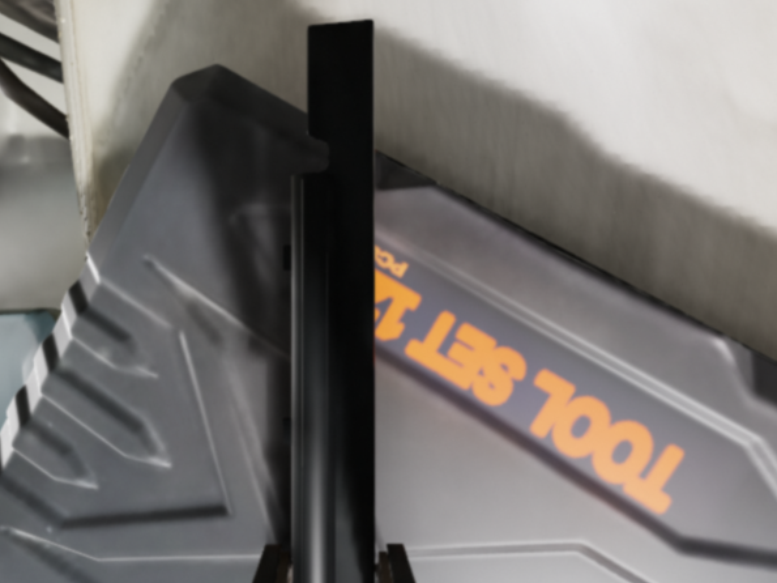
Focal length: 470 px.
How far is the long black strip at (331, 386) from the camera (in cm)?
10.8
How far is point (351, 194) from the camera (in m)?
0.108
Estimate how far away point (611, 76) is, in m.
0.208
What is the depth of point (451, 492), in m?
0.148
